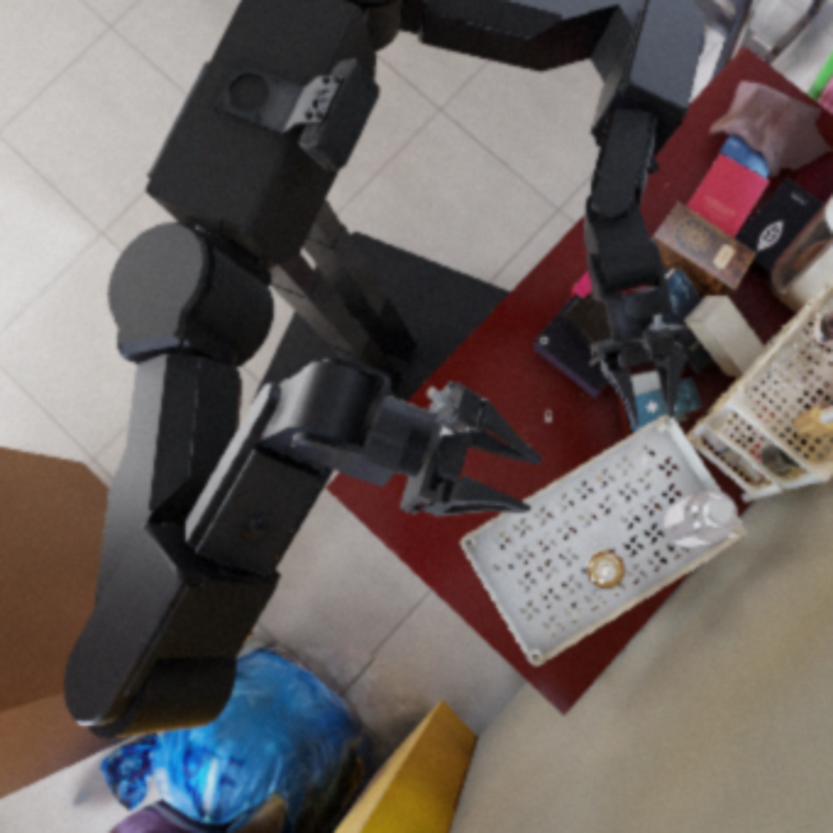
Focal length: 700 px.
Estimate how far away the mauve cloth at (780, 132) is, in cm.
135.2
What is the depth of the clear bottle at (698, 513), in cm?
83.1
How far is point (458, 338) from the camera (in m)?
1.839
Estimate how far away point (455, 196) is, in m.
2.152
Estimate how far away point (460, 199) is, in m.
2.150
